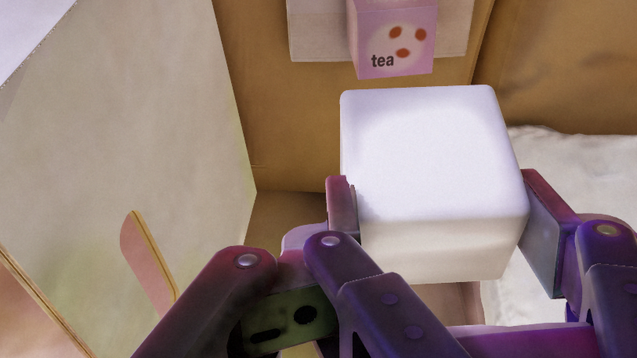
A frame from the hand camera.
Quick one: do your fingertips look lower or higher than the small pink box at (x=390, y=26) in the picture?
lower
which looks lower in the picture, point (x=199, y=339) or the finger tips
point (x=199, y=339)
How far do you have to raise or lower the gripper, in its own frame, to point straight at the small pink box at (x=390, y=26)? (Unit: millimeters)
15 millimeters up
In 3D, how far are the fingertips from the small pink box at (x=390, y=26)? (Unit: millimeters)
roughly 259 millimeters
